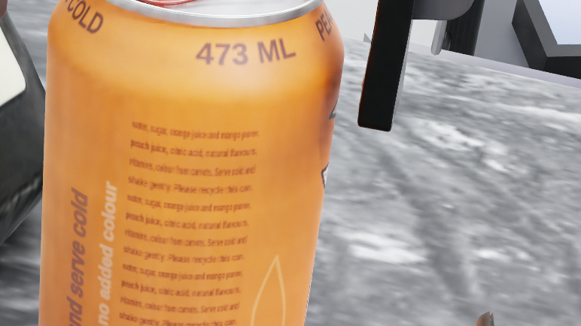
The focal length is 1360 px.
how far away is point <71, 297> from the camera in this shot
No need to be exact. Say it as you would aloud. Thirty-one centimetres.
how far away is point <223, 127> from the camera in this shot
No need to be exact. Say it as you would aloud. Twenty-eight centimetres.
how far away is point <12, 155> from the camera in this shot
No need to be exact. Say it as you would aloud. Forty-five centimetres.
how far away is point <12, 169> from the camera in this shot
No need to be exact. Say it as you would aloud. Forty-five centimetres.
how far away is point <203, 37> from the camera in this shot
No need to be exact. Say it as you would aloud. Twenty-eight centimetres.
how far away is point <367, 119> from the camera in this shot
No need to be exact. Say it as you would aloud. Twenty-nine centimetres.
